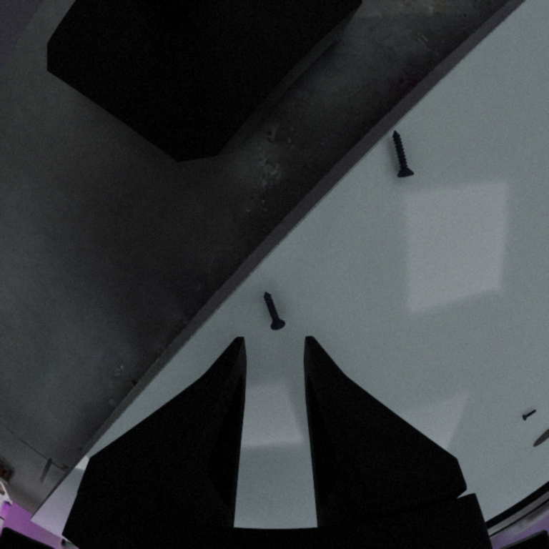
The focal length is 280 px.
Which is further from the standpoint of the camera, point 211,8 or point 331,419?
point 211,8

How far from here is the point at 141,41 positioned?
42.3 cm

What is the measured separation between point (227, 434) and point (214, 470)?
0.044 ft

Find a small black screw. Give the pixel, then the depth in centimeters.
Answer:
[402,160], 9.8 centimeters

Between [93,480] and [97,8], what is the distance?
2.766ft

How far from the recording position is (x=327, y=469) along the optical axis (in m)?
0.077

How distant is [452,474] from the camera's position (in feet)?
0.108

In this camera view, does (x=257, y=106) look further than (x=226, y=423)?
Yes

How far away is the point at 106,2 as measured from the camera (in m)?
0.361

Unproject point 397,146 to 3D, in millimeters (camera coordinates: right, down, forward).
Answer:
(48, -50, 96)

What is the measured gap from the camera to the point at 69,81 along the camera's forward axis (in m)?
0.443

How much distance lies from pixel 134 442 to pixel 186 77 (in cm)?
63.1

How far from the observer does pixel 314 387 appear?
82mm

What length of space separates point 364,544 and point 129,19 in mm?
789

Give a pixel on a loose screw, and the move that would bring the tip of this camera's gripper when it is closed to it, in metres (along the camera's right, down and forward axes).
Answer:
(271, 307), offset (-0.002, -0.015, 0.015)

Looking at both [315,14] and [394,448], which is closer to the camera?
[394,448]

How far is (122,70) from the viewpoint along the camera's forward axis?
45.0cm

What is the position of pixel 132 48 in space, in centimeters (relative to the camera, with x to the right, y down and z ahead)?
(-31.1, -49.4, 42.9)

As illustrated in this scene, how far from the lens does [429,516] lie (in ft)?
0.091
